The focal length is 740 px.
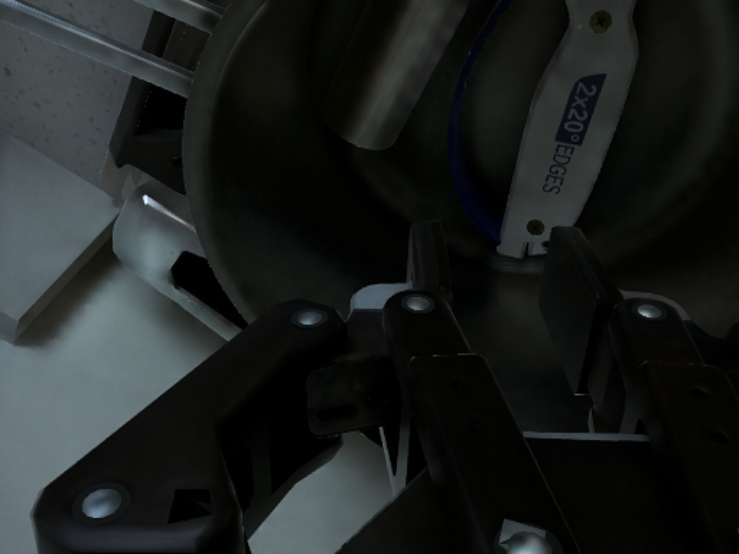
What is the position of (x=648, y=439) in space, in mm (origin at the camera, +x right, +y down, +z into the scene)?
(39, 23, 104)

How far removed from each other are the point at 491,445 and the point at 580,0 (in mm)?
192

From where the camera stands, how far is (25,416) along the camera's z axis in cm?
34.5

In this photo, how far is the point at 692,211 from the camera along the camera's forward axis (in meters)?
0.274

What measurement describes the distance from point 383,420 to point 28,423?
27.2cm

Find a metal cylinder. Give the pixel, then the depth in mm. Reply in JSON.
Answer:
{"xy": [373, 120], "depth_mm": 264}

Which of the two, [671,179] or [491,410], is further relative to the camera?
[671,179]

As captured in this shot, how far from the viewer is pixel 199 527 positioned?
0.081m

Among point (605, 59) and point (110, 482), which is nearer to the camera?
point (110, 482)

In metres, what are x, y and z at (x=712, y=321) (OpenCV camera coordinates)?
(0.106, 0.014, 0.228)

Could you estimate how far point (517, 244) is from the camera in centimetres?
30.1

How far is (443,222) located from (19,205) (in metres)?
0.230

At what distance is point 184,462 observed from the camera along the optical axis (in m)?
0.090

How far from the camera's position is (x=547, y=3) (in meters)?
0.255

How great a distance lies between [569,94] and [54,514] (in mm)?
223

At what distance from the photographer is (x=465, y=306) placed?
0.970 feet

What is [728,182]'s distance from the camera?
0.847 feet

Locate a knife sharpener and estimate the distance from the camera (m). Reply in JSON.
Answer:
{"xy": [560, 104], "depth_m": 0.260}
